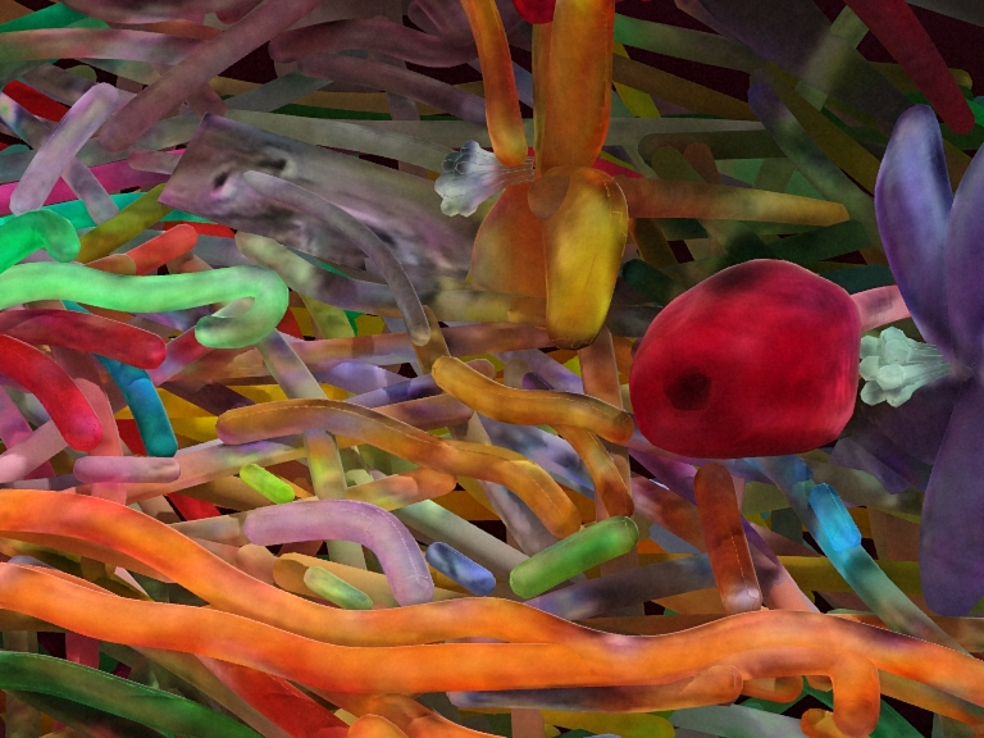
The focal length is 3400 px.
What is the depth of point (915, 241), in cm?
55.7
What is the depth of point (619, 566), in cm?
54.8
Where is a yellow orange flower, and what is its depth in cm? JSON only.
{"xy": [563, 249], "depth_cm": 56.5}
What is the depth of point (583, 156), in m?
0.580
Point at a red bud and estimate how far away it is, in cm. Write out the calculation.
Location: (769, 385)
Edges: (744, 457), (788, 261)
Span in the image = sqrt((788 - 744)^2 + (457 - 261)^2) = 201 px
True span: about 3.2 cm
Distance from the camera = focal length * true span / span in the image = 3400 * 3.2 / 201 = 54.1 cm
